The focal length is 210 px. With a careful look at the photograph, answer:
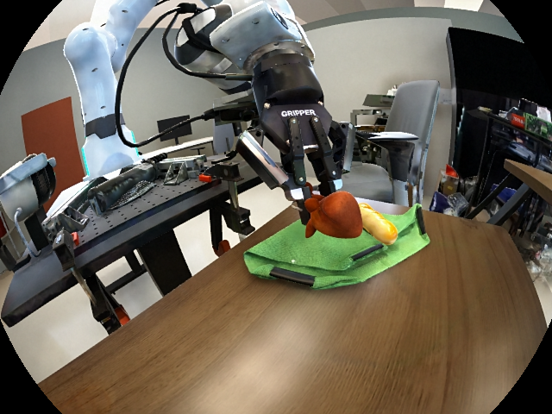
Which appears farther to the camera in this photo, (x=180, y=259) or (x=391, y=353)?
(x=180, y=259)

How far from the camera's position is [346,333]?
0.485 ft

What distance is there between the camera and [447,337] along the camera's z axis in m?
0.111

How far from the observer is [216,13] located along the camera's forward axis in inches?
6.45

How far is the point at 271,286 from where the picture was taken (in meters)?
0.212

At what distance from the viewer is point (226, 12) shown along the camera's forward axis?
0.549 ft

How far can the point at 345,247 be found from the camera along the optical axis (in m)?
0.241

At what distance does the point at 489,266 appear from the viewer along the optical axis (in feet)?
0.523

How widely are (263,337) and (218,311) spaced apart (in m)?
0.056

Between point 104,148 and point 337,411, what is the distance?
58.2 centimetres

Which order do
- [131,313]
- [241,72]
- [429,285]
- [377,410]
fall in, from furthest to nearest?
[131,313] > [241,72] > [429,285] > [377,410]

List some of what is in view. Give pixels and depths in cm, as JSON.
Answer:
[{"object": "yellow bread roll", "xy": [373, 222], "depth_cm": 25.6}, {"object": "reddish-brown plush toy", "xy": [343, 210], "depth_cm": 16.2}]

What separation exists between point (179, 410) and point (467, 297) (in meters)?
0.291

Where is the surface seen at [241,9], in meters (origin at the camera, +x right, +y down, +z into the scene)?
(-0.041, -0.241, 0.164)

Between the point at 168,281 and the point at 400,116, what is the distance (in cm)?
125.6

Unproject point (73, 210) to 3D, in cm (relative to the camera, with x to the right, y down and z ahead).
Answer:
(-34.3, 0.5, 22.7)

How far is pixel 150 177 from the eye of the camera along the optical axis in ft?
1.248
